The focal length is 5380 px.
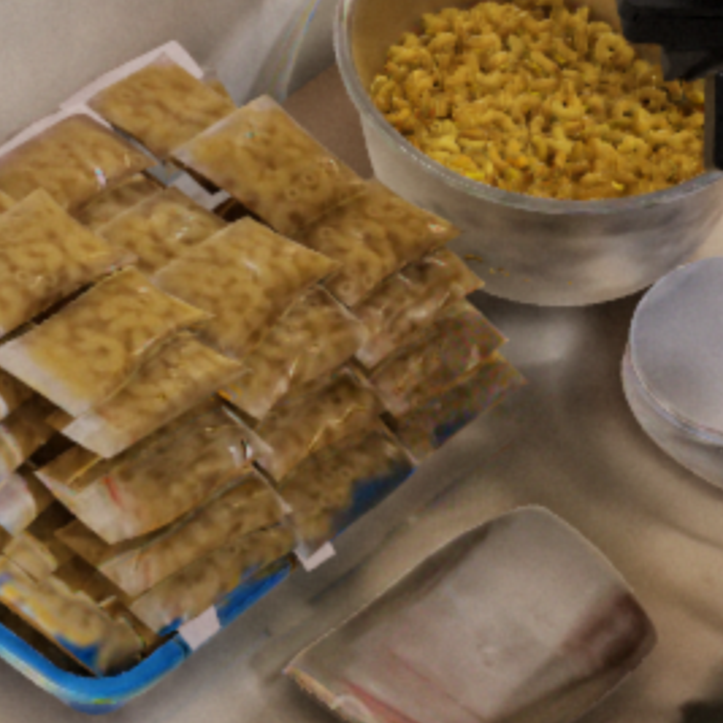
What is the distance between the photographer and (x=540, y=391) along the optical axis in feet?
7.968

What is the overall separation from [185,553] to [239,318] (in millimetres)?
103

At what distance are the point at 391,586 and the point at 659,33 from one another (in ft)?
0.867

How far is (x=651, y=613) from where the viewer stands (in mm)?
2347

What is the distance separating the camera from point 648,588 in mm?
2356

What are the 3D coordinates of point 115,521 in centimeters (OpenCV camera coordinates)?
(-10.3, 6.7, 223.9)

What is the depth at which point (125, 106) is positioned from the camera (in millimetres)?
2368

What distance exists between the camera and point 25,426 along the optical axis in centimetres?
225.8

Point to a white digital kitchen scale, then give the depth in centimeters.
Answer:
(689, 388), 239.5 centimeters

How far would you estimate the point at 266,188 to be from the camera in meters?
2.326

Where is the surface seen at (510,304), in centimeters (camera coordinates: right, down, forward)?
(6.8, -2.6, 246.3)

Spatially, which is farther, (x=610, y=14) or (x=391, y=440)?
(x=610, y=14)

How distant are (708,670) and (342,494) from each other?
17.6 centimetres

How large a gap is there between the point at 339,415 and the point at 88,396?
0.129 m

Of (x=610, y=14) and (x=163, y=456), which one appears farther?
(x=610, y=14)

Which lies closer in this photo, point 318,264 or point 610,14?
point 318,264

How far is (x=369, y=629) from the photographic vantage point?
90.41 inches

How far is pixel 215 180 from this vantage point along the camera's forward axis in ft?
7.656
